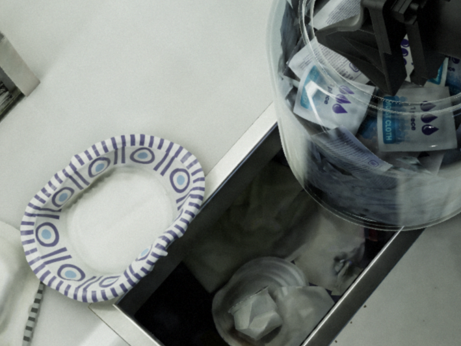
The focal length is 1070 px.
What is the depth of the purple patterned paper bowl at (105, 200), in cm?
93.7
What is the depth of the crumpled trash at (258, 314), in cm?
113.7
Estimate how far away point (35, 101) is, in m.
1.026
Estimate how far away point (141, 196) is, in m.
0.987
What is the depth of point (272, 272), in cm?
113.5
